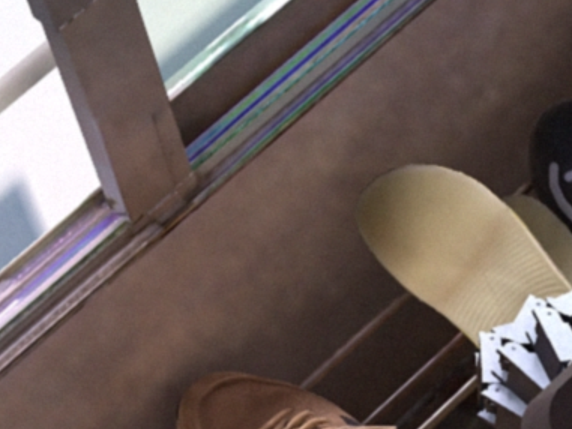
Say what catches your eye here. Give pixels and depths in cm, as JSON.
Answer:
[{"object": "pale yellow slipper", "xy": [476, 233], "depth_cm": 216.1}]

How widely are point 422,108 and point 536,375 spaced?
1.131ft

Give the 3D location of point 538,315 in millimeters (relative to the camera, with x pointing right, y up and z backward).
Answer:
(173, -69, -2001)

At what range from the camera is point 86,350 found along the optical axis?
212.5 cm

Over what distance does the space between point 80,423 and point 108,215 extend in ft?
0.527

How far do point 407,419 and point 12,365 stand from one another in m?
0.451

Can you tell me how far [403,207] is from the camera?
2195 millimetres

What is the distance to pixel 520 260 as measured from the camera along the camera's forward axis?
2.135m

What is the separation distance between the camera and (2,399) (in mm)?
2083

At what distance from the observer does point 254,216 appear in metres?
2.189

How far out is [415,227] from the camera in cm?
218.7

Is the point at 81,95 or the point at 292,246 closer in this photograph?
the point at 81,95

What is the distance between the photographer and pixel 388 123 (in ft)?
7.393

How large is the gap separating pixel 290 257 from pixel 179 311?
4.54 inches

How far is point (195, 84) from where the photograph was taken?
2119 millimetres

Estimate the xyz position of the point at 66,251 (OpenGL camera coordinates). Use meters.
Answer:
(-0.158, -0.027, -2.118)
